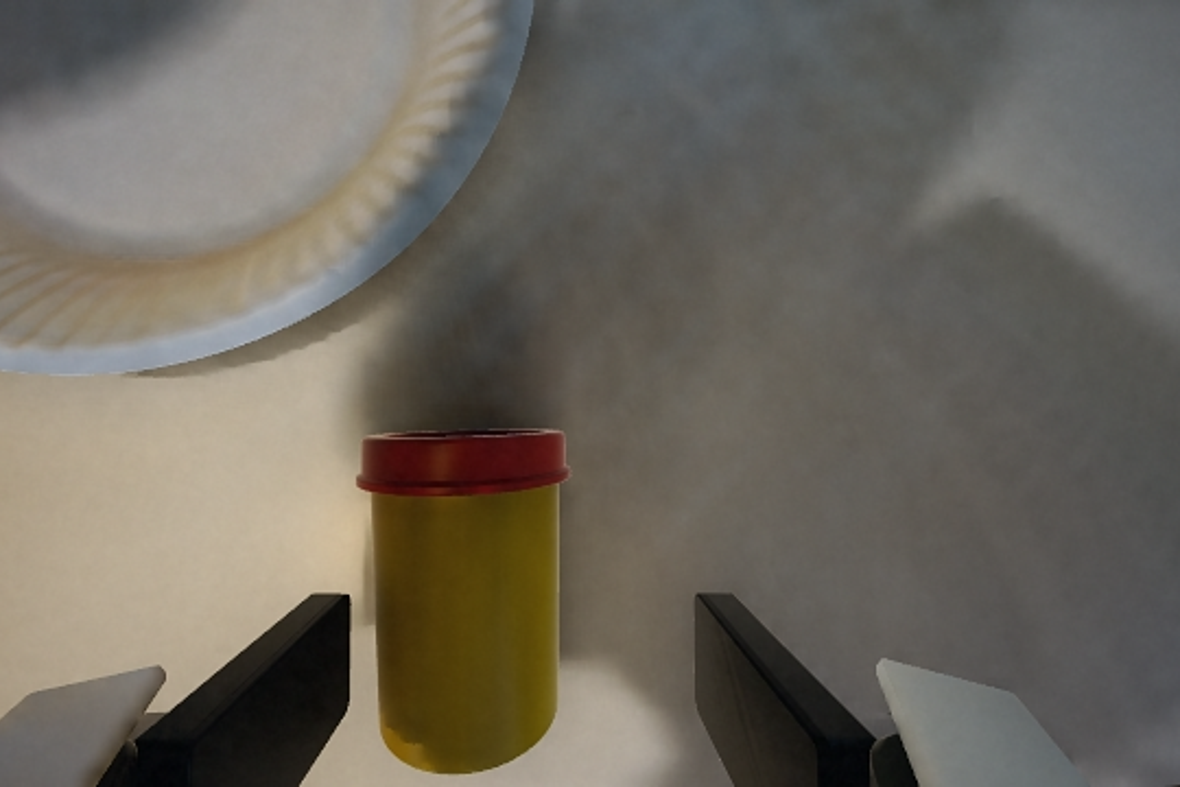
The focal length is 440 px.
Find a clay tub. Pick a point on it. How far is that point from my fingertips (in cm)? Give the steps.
Where the fingertips would meet: pixel (524, 633), depth ≈ 8.7 cm
Clay tub: pixel (438, 567), depth ≈ 7.4 cm
Ahead = object depth - fingertip depth = 7.4 - 8.7 = -1.3 cm
Right of the fingertips ≈ -1.4 cm
Down from the fingertips ≈ -1.8 cm
Total distance = √(ahead² + right² + down²) = √((-1.3)² + (-1.4)² + (-1.8)²) = 2.6 cm
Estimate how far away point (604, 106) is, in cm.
13.0
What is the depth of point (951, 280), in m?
0.12
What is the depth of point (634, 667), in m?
0.11
